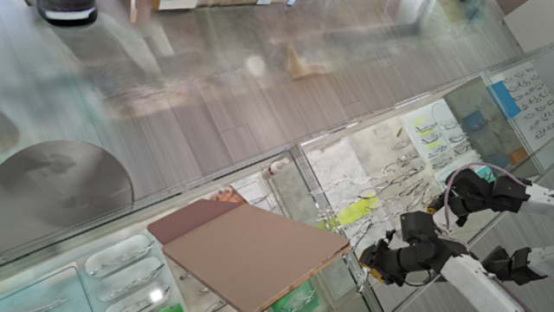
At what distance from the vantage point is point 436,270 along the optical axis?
66.5 centimetres

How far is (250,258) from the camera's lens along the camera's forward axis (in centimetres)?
58.7

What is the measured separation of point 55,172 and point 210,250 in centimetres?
61.8

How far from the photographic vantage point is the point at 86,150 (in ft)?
3.350

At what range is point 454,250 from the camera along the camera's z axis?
651 millimetres

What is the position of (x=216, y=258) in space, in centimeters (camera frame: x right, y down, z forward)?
(-10.9, 18.6, 61.0)

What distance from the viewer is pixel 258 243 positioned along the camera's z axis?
625mm

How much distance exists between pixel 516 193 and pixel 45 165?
1252 millimetres

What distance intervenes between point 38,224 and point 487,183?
1.205 m

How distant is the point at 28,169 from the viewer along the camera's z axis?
0.939 m

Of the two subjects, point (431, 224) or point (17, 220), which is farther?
point (17, 220)

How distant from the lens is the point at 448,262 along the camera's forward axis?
648mm

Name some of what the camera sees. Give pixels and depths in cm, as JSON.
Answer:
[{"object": "rectangular wooden panel", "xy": [241, 275], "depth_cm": 55.0}, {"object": "dark framed eyeglasses", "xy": [402, 159], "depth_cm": 108.7}]

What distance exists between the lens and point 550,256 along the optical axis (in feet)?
2.964

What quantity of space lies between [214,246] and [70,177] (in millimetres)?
589

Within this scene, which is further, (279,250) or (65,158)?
(65,158)

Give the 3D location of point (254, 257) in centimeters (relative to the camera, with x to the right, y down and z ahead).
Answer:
(-4.0, 17.8, 58.7)

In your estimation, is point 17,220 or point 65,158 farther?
point 65,158
